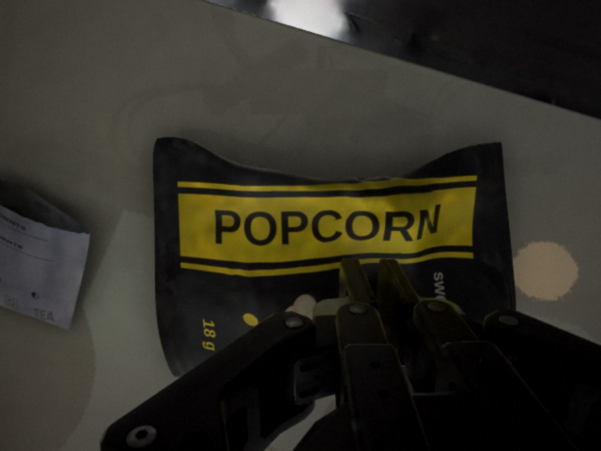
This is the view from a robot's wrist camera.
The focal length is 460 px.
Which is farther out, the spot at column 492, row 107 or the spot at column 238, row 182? spot at column 492, row 107
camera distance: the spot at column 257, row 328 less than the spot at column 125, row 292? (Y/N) Y.
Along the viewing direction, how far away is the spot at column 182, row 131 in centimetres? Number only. 22.1
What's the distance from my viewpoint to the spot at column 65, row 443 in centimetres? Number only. 26.9
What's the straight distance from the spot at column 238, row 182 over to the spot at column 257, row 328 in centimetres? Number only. 8.1
